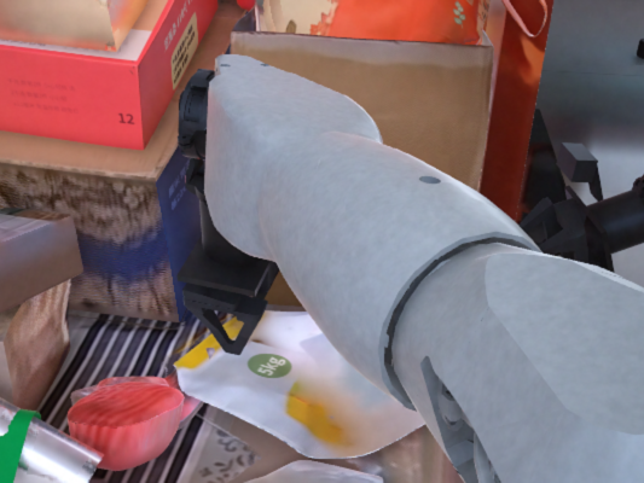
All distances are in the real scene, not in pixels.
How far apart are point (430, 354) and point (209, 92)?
305mm

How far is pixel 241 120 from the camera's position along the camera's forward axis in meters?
0.523

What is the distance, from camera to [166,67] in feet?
3.249

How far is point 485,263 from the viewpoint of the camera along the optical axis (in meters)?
0.343

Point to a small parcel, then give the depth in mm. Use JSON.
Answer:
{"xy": [39, 243], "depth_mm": 919}

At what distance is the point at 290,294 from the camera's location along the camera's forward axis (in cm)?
115.1

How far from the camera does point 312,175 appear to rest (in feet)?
1.511

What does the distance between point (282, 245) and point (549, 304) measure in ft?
0.604

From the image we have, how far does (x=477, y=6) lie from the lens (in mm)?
1011

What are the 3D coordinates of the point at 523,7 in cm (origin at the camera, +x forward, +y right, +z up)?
(127.8, 29.1, 33.7)

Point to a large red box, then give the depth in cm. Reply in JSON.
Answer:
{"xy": [69, 102], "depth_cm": 94.7}

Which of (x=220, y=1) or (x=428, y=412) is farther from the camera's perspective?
(x=220, y=1)

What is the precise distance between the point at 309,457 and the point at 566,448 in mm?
657

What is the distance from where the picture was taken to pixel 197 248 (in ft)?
2.392

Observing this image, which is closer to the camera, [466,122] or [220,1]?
[466,122]

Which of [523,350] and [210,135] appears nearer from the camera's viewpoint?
[523,350]

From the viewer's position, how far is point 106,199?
3.221 ft

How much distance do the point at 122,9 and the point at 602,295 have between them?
28.47 inches

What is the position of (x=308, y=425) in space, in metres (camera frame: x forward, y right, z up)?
(0.941, -0.014, -0.196)
